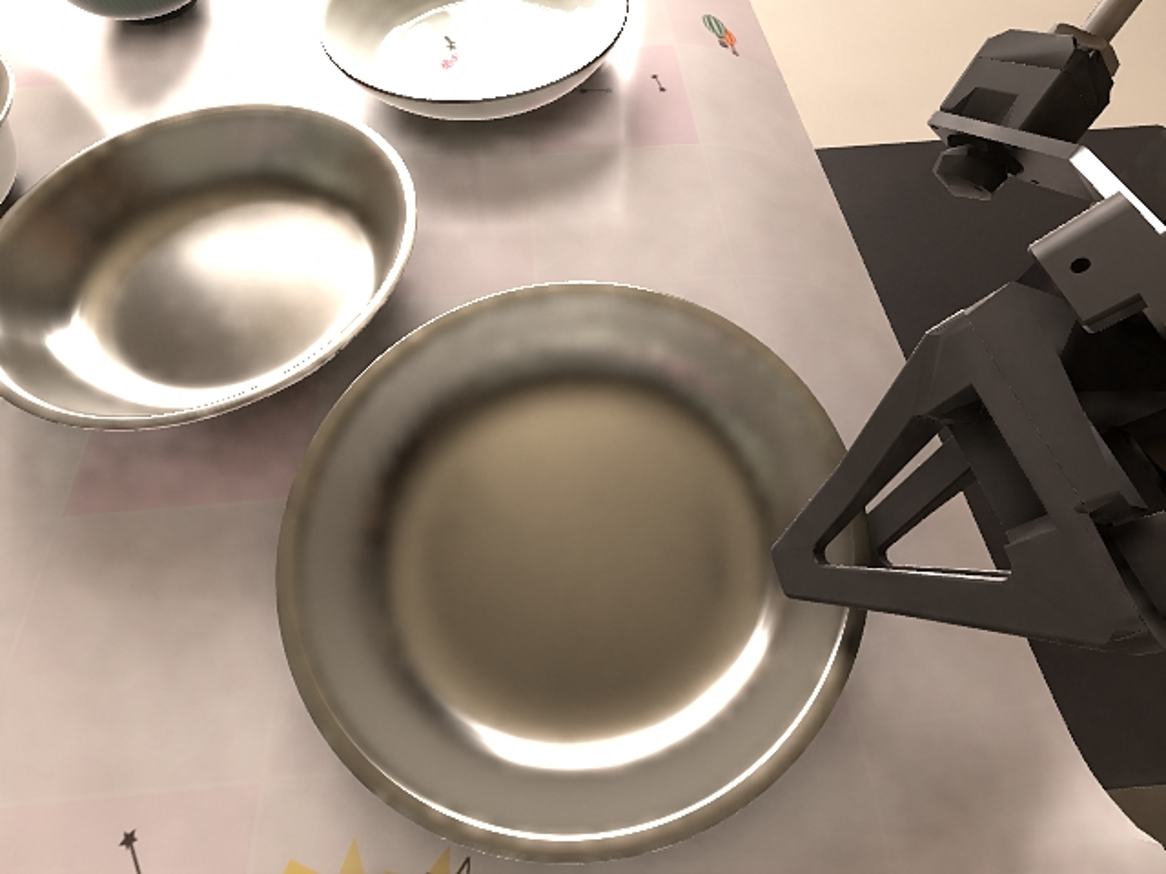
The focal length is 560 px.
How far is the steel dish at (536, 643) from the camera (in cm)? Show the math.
True span ≈ 18.7 cm
Edge pixels: (531, 286), (603, 861)
Apparent span = √((603 − 531)² + (861 − 286)²) = 579 px
Distance from the camera = focal length × true span / apparent span = 560 × 18.7 / 579 = 18.1 cm
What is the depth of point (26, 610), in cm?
20.5
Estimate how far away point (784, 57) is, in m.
1.116
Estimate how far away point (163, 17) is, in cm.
37.4
